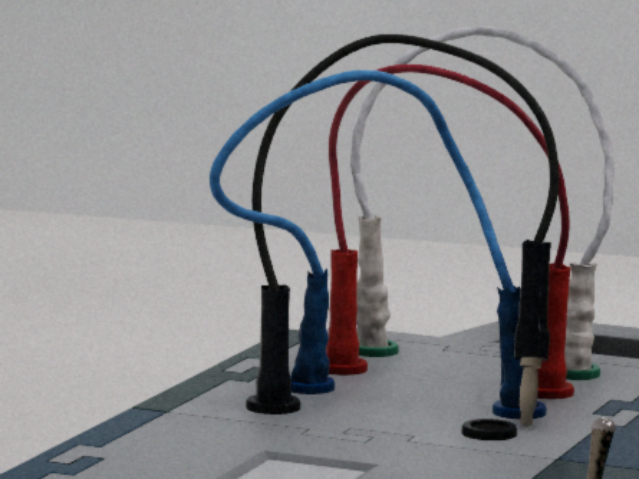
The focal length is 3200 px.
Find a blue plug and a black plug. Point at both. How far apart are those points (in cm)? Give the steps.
Blue plug: at (308, 356), depth ≈ 80.6 cm
Black plug: at (533, 320), depth ≈ 78.1 cm
Offset in the image plane ≈ 5.8 cm
Depth offset = 80.6 - 78.1 = 2.5 cm
Total distance = √(offset in the image plane² + depth offset²) = √(5.8² + 2.5²) = 6.3 cm
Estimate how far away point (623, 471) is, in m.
0.743
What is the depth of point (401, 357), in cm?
84.9
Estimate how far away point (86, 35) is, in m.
1.455
